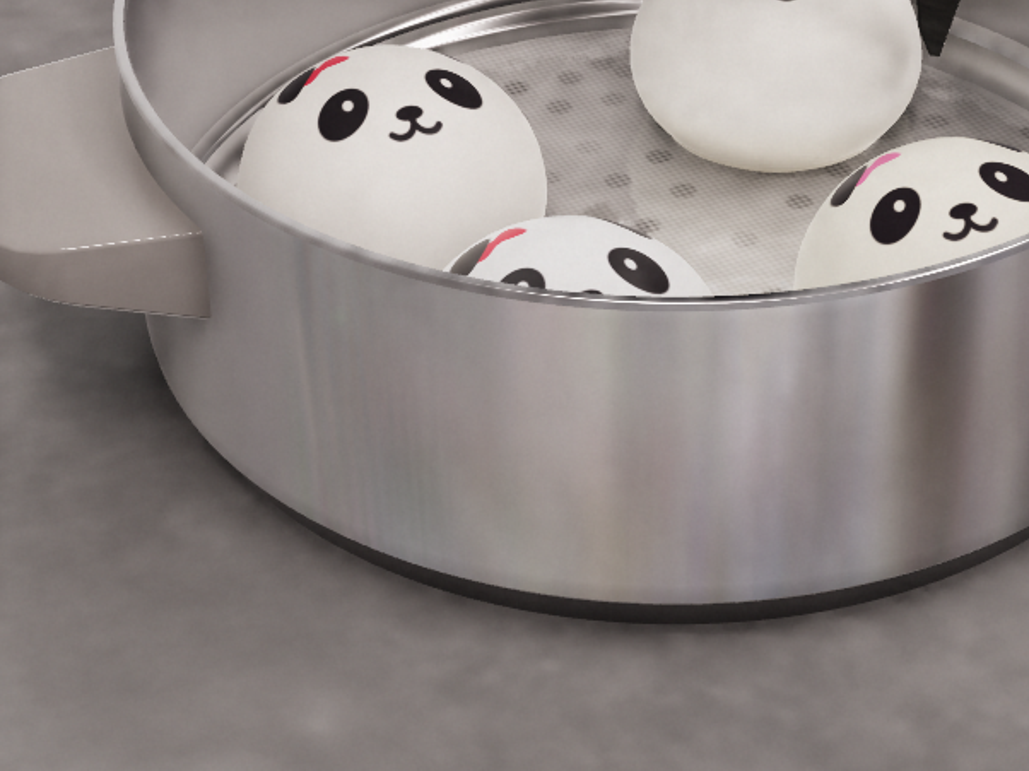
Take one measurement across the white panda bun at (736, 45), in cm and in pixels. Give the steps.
Physical size ~ 6.9 cm
Opposite edges: (631, 45), (921, 45)
Apparent size = 921 - 631 = 290 px
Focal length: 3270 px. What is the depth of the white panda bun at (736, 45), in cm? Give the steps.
Distance = focal length * physical size / apparent size = 3270 * 6.9 / 290 = 77.8 cm
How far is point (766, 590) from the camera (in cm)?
64.0
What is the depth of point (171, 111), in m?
0.747
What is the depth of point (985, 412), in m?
0.634
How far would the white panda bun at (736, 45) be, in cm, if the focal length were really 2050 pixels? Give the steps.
Distance = focal length * physical size / apparent size = 2050 * 6.9 / 290 = 48.8 cm
